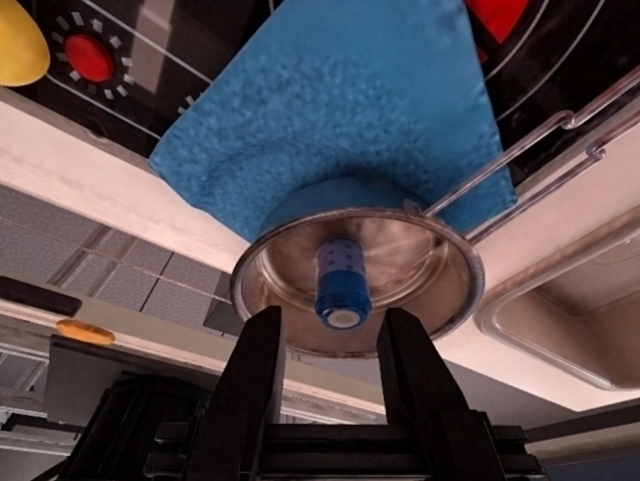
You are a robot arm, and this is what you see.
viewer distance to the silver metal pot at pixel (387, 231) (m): 0.122
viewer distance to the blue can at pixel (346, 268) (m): 0.110
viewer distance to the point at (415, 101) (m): 0.087
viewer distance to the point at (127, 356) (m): 0.222
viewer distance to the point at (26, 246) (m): 1.051
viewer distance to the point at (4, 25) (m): 0.069
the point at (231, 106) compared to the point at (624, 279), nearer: point at (231, 106)
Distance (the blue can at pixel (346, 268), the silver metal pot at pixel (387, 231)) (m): 0.027
